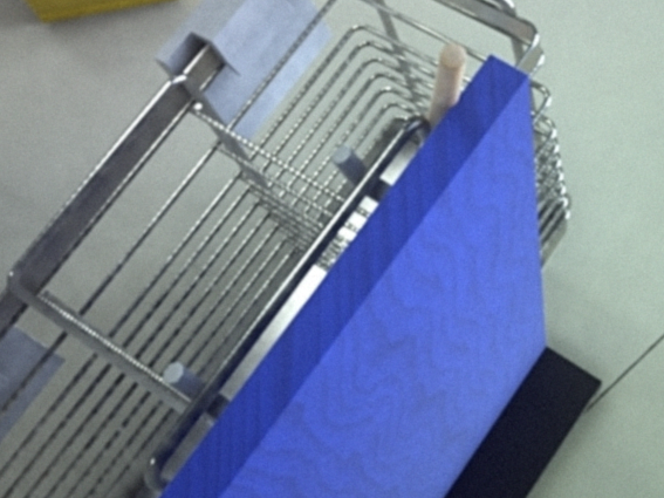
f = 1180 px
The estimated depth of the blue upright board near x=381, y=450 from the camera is 31.3 centimeters.
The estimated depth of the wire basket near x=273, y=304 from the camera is 26.0 centimeters.
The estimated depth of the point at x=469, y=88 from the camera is 24.6 centimeters.
